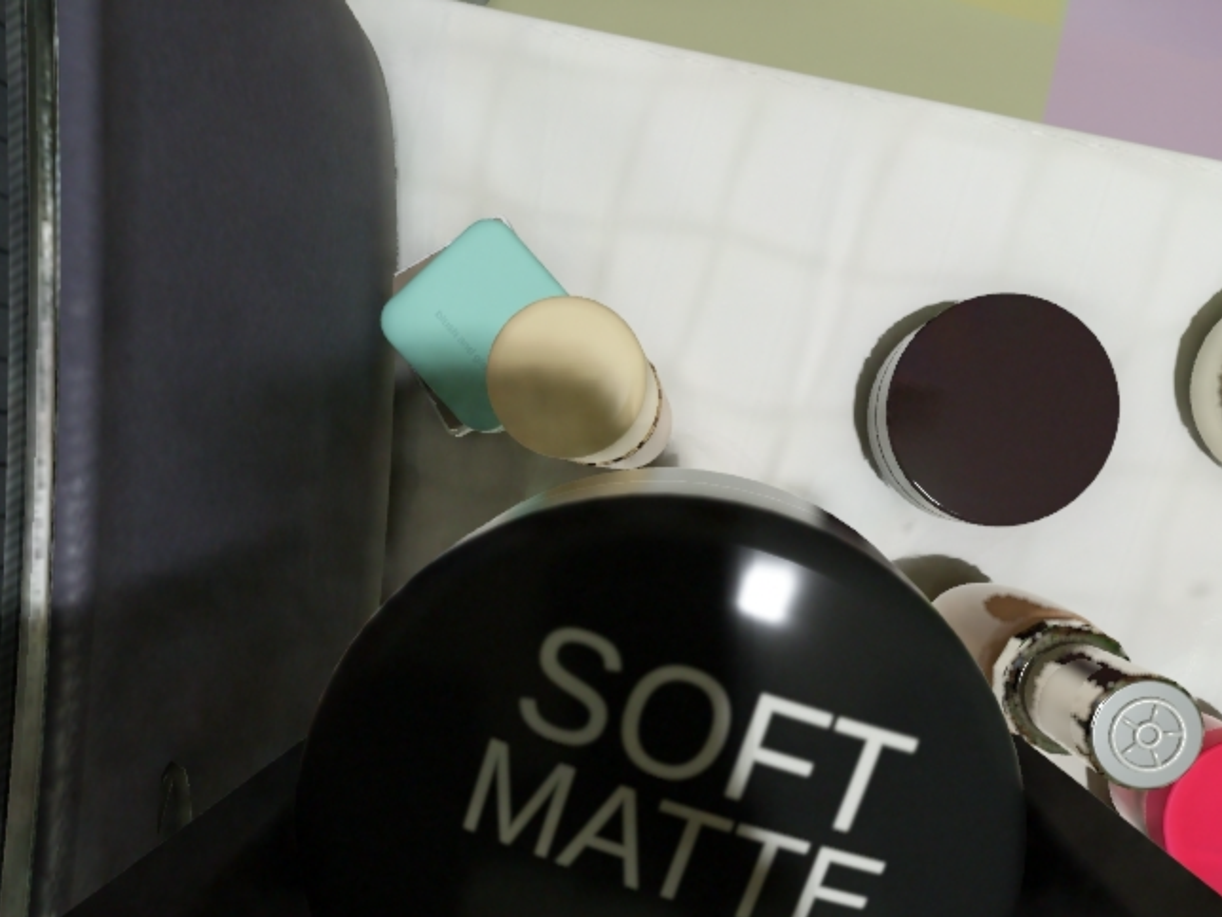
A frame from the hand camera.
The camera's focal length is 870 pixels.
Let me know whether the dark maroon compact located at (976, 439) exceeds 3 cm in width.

yes

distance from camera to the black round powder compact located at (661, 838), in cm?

8.4 cm

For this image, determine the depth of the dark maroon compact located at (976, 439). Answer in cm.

27.3 cm

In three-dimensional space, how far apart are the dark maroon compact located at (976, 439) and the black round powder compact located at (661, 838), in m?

0.219 m

